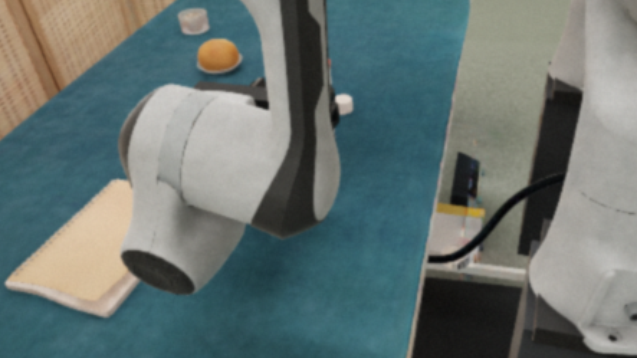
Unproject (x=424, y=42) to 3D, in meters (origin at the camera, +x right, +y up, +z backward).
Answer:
(0.213, 0.272, -1.158)

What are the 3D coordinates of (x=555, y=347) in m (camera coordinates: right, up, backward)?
(0.247, -0.175, -0.579)

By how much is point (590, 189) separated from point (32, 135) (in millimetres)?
858

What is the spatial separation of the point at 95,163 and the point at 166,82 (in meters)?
0.260

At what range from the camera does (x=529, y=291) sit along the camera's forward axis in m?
0.619

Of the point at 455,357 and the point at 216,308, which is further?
the point at 455,357

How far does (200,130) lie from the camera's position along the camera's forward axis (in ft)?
1.497

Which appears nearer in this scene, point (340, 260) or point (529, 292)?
point (529, 292)

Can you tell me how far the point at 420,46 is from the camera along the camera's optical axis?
1143 millimetres

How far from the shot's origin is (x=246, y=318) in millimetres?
623

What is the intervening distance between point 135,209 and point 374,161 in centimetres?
42.4

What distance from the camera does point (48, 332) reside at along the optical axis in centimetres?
63.3

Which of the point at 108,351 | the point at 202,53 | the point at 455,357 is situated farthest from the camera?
the point at 455,357

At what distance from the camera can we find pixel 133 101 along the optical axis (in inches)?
41.32

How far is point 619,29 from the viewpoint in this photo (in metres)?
0.448

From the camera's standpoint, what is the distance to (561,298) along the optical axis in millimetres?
557

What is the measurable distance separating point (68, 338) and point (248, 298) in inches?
7.53
